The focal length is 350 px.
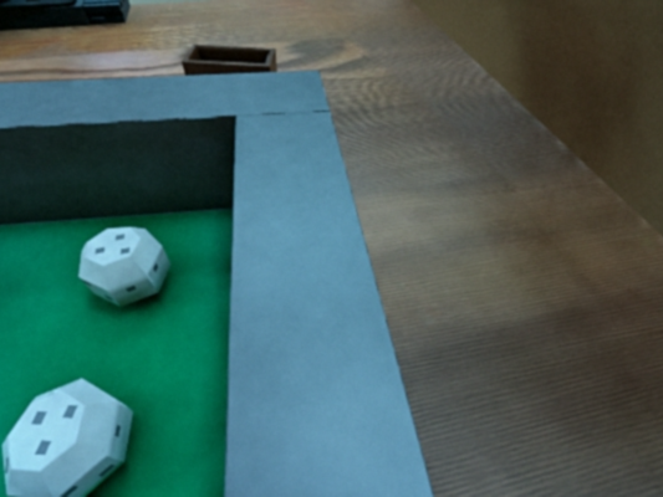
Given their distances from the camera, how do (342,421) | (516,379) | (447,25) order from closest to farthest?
(342,421) → (516,379) → (447,25)

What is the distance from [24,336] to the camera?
96 millimetres

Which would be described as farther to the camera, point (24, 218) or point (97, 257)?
point (24, 218)

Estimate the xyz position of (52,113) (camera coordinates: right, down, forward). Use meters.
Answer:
(-0.081, -0.039, 0.098)

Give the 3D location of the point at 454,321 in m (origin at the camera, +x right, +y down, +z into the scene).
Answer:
(0.067, 0.040, 0.196)

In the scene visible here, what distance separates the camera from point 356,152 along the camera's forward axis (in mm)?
285

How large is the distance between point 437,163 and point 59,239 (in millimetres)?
249

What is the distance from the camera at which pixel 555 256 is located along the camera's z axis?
22.9 centimetres

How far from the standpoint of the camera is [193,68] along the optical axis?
252 mm

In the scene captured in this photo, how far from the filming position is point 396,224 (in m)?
0.24

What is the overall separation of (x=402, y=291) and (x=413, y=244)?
37 millimetres

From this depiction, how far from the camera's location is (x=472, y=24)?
392mm

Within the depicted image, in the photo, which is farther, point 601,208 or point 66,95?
point 601,208

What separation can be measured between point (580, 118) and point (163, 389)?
339 millimetres

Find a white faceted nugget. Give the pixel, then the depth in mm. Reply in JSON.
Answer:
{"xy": [56, 423], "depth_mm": 67}

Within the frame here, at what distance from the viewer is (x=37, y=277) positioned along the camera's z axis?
0.11 metres

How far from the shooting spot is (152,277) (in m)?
0.10

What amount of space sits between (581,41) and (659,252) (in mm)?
166
